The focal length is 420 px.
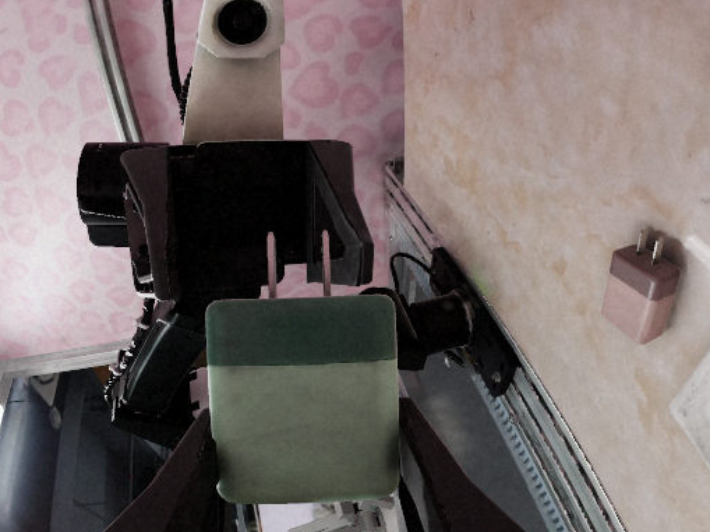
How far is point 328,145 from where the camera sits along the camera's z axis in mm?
179

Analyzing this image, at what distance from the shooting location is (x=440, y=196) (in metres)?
0.513

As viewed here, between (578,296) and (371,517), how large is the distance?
0.942m

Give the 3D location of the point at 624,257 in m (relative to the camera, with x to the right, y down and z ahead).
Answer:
(0.156, -0.004, 0.210)

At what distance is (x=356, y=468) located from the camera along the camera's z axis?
8.1 cm

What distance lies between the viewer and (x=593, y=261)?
270 mm

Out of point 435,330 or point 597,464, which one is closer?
point 597,464

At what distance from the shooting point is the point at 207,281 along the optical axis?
187 millimetres

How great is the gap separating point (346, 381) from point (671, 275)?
20.6cm

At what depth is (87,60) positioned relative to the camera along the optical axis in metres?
0.455

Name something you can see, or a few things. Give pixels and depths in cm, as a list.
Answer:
- pink plug (636, 275): 20.1 cm
- green plug (325, 433): 8.1 cm

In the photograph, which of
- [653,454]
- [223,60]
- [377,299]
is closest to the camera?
[377,299]

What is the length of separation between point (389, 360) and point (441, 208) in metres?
0.452

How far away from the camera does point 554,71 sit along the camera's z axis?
0.258 m

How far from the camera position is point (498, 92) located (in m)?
0.334

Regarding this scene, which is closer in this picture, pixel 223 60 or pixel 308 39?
pixel 223 60

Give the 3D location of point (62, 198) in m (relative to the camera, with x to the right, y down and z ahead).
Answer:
(-0.478, -0.110, 0.568)

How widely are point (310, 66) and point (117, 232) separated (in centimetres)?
42.0
